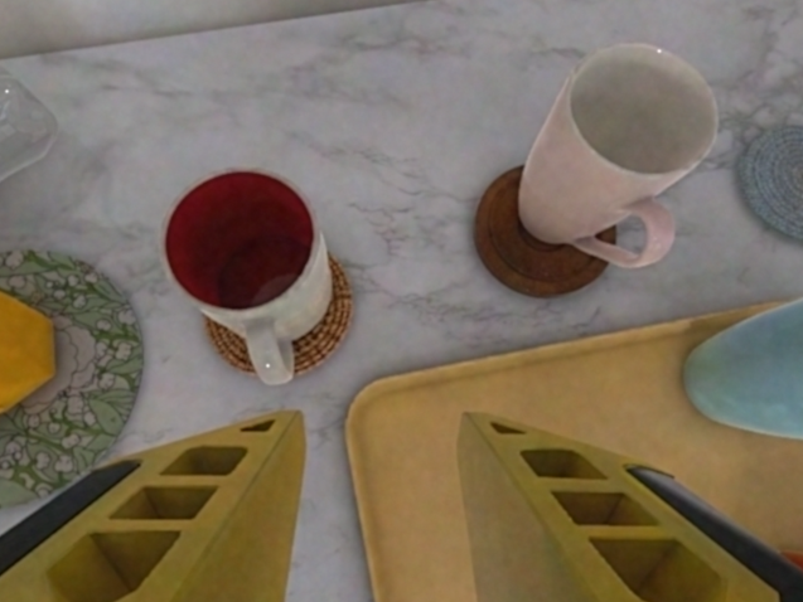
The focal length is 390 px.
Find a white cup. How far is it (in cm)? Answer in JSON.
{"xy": [236, 223], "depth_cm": 25.5}
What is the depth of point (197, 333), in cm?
28.4
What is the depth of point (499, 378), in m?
0.280
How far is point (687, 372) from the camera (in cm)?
27.6
